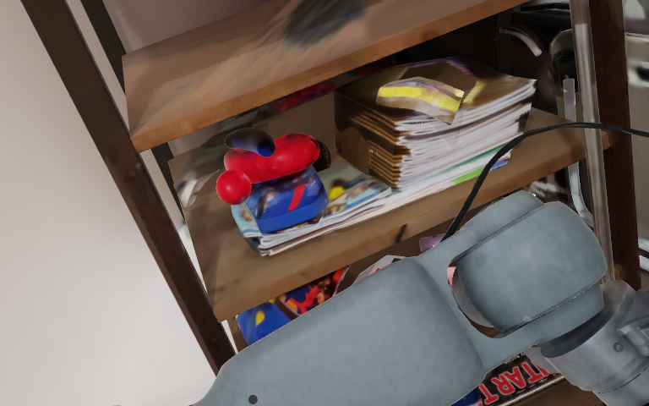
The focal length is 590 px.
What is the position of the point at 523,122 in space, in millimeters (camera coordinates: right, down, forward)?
(225, -91, 668)

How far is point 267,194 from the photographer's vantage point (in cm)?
66.1

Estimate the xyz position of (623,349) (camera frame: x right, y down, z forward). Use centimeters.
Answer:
(18.5, 9.1, 36.6)

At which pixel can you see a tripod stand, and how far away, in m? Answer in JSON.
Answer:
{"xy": [586, 66], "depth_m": 0.533}

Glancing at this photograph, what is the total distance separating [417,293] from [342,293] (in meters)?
0.049

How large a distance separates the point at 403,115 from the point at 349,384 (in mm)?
346

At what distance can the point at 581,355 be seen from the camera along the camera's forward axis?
0.376 m

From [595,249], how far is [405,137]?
0.286 metres

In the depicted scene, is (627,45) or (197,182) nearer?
(627,45)

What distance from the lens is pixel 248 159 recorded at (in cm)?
66.8

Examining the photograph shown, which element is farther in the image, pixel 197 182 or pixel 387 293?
pixel 197 182

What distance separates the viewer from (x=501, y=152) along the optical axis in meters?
0.505

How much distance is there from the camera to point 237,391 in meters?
0.372

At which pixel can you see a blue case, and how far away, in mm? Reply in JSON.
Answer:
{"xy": [289, 198], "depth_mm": 641}

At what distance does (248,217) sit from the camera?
0.679 meters

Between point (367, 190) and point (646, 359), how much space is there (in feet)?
1.136

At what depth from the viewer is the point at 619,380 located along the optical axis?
1.236ft

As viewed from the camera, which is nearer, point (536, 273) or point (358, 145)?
point (536, 273)

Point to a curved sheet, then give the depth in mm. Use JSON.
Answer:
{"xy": [421, 97], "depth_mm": 642}

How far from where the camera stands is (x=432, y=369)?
364mm
